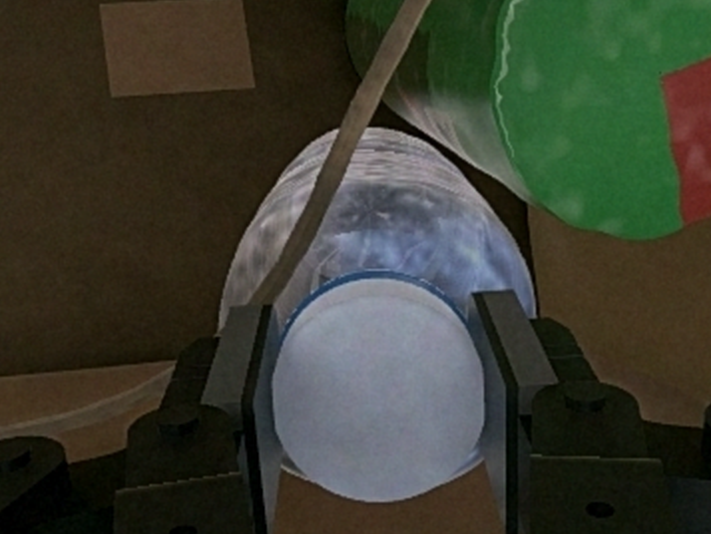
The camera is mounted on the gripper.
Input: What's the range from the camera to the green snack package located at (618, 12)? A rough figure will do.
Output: 19 cm
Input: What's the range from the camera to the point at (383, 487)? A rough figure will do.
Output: 15 cm
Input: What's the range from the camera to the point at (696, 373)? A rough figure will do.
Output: 29 cm
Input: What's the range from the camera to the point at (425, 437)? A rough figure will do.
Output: 14 cm
